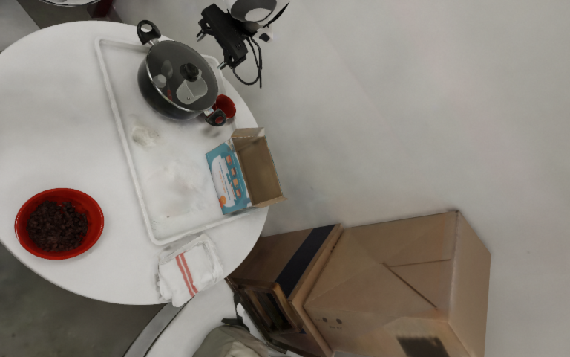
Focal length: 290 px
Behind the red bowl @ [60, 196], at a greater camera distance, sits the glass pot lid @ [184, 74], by 21.8 centimetres.
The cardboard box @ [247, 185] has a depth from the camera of 115.4 centimetres.
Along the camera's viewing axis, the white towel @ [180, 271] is 83.8 centimetres out.
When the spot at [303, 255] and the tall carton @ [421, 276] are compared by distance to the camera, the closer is the tall carton @ [421, 276].
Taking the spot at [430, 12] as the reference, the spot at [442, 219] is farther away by 25.1 centimetres.
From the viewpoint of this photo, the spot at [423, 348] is 92.9 centimetres away.
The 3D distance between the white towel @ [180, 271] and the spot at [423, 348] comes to 79.8 centimetres.
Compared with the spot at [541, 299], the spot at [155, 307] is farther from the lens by 41.5 centimetres.
